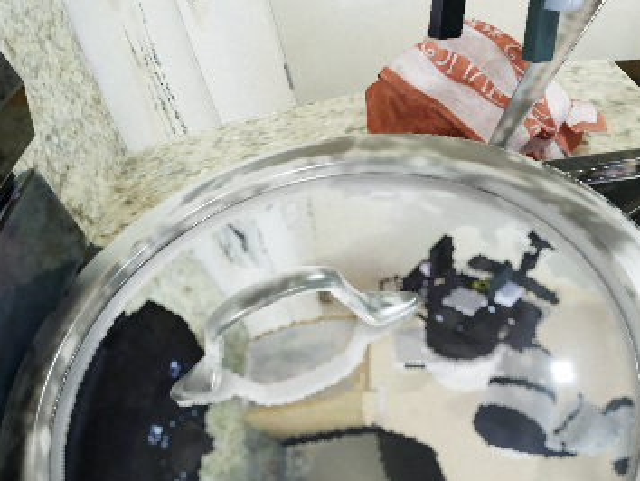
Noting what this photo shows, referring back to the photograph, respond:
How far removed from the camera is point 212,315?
0.605ft

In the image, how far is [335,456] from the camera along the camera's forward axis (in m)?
0.17

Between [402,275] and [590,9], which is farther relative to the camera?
[590,9]

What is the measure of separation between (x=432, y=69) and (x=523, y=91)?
12.8cm

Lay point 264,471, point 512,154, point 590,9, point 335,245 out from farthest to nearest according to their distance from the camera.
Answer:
point 590,9
point 512,154
point 335,245
point 264,471

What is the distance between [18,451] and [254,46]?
148.5 centimetres

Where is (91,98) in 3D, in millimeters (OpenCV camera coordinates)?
(-273, -169, 587)

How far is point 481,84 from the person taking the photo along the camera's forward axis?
386mm

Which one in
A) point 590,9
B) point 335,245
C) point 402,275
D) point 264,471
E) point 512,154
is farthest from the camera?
point 590,9

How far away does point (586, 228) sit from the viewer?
219mm

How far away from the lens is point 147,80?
772 millimetres

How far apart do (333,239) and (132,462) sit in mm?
132

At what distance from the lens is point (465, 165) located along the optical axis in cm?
27.3

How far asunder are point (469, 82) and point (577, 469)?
0.32 m

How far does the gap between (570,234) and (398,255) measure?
0.266 ft

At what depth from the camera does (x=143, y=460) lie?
0.19m

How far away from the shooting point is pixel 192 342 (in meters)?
0.22

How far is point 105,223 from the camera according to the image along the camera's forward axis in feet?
1.81

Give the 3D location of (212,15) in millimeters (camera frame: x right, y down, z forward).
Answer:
(-256, -511, 1146)

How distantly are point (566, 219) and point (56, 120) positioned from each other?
0.49 meters

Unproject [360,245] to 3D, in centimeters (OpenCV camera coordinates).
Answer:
(1.8, 0.2, 24.2)

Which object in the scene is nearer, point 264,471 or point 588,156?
point 264,471

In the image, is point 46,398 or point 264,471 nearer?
point 264,471
